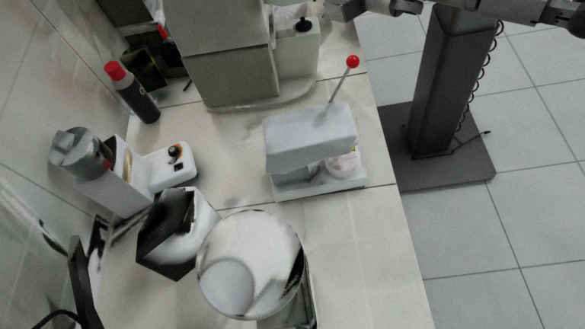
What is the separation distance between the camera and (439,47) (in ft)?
3.78

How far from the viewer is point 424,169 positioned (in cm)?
164.7

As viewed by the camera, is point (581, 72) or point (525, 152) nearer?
point (525, 152)

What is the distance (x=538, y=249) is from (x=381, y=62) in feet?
3.95

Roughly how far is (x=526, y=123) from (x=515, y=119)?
53 mm

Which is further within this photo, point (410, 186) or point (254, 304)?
point (410, 186)

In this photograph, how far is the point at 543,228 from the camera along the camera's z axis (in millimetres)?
1488

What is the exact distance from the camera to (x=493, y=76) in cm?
189.3

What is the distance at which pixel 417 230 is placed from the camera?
1561 millimetres

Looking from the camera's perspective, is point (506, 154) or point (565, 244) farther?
point (506, 154)

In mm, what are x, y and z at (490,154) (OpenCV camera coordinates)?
(917, -44, 1681)

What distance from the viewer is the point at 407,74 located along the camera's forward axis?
198.5 centimetres

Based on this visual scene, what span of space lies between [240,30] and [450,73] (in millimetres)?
826

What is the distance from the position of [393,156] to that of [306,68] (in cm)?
97.8

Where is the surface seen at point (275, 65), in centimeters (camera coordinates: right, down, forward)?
(-3.9, -22.7, 83.3)

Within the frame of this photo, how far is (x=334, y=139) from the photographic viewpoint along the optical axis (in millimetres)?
572

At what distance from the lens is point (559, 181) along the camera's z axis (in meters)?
1.57

